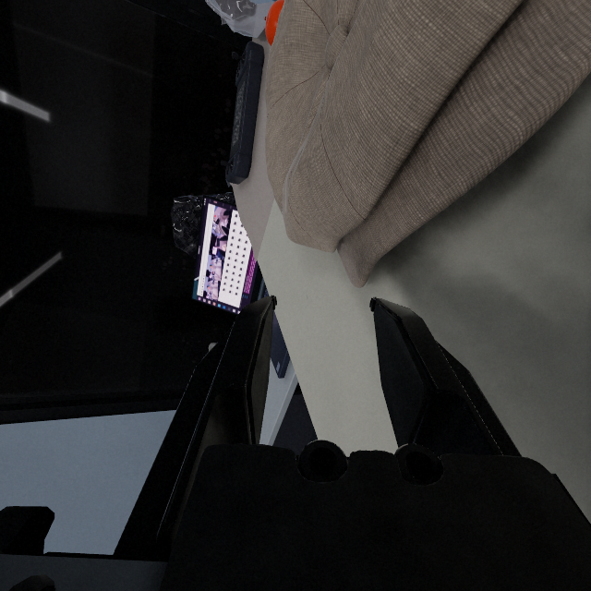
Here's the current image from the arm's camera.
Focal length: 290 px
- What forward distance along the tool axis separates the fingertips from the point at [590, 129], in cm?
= 1.8
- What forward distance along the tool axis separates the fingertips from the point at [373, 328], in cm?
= 5.1
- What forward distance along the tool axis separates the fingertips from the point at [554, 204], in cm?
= 1.2
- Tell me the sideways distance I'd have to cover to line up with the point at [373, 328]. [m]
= 0.036 right
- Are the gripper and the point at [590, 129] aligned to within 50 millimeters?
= No.
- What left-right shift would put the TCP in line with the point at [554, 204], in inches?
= 3.1 right
